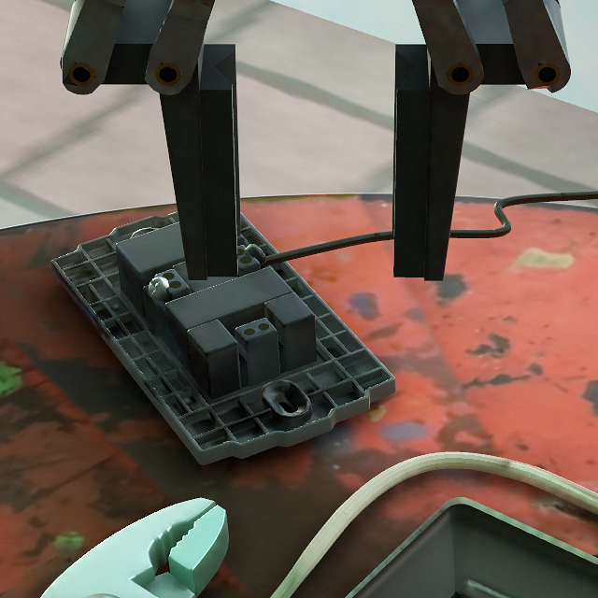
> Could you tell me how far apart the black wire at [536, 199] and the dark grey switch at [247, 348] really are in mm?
118
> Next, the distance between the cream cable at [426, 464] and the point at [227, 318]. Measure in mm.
71
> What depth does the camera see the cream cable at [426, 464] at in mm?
580
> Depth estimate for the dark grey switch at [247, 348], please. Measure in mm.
598
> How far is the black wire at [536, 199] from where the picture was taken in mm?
666
